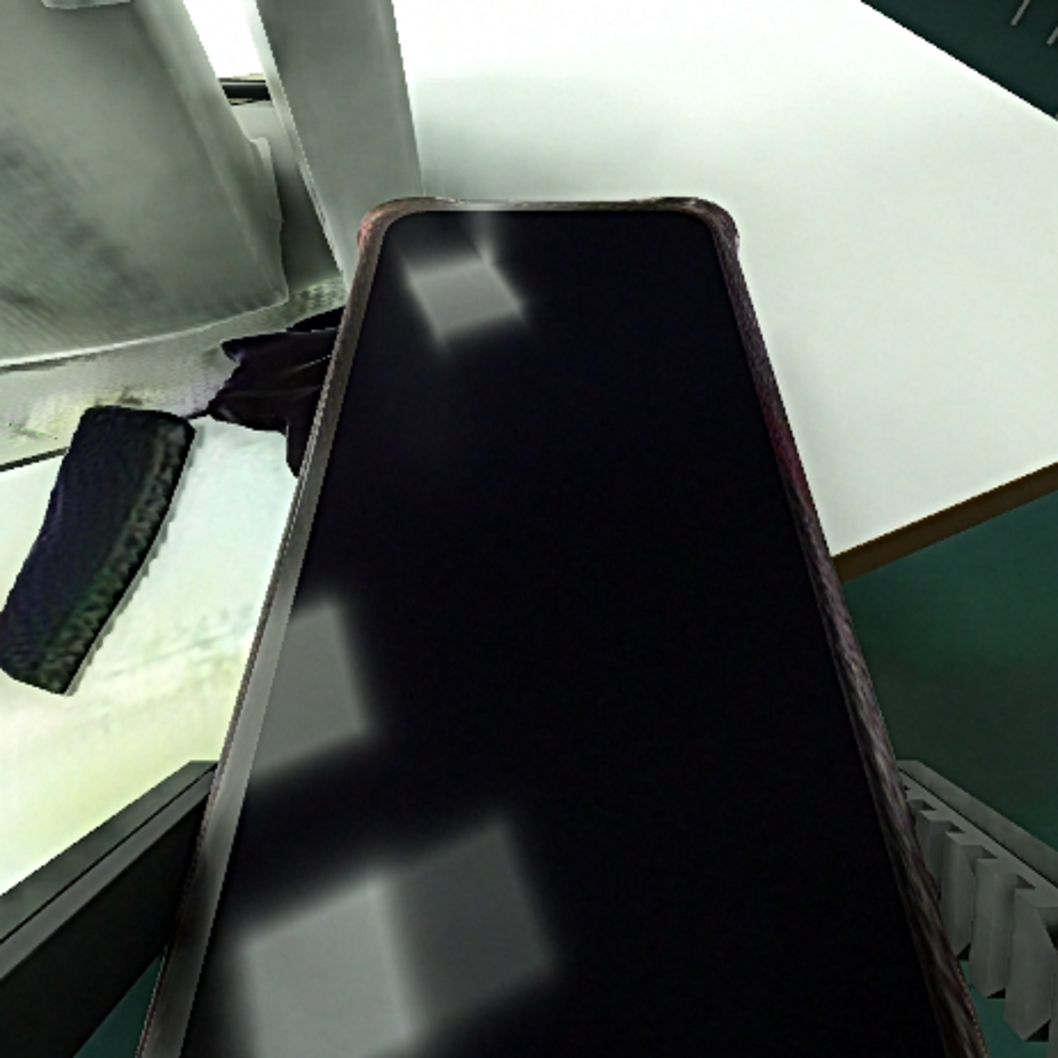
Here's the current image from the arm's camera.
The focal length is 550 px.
Longest side of the black cloth strip — how long? In inches, please.
=> Estimated 2.9 inches.
